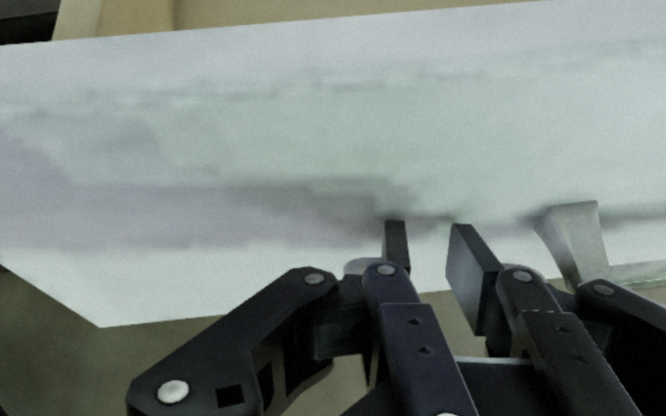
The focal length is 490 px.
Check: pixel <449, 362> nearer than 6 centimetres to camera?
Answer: no
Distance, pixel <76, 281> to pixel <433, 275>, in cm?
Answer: 14.9
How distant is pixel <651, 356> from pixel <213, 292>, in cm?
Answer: 15.9
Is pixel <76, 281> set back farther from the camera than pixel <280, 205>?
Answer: yes
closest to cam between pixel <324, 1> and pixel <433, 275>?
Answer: pixel <433, 275>
